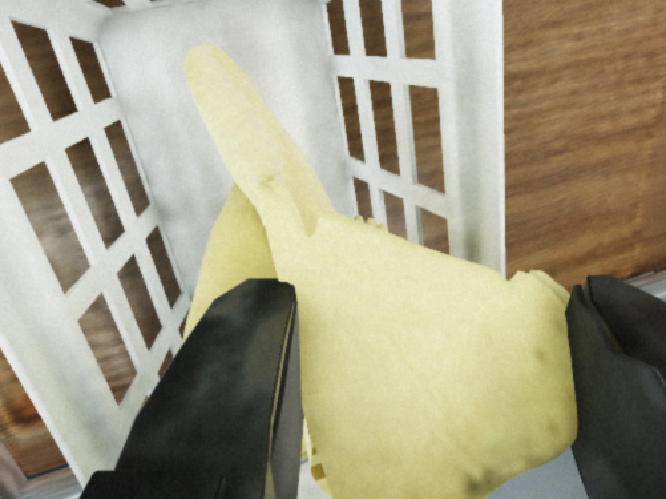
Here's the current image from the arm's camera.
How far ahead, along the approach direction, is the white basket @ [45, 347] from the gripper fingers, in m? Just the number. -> 0.008
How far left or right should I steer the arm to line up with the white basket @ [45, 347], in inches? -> 3.0 left
